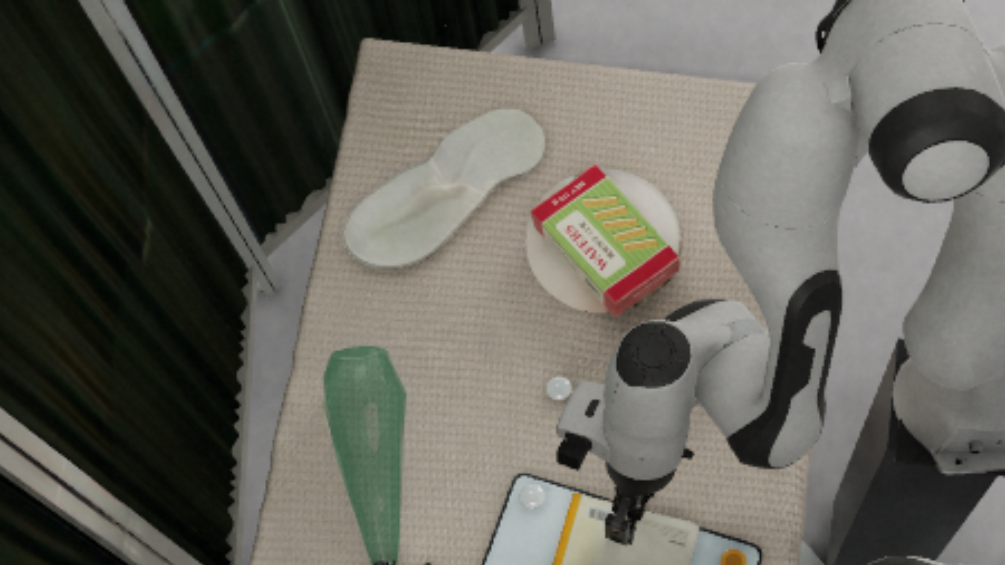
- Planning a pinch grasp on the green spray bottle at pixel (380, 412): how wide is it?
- 0.08 m
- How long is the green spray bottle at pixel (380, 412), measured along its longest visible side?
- 0.22 m
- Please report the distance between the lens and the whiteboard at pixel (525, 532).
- 1.75 m
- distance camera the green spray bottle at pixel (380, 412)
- 1.72 m
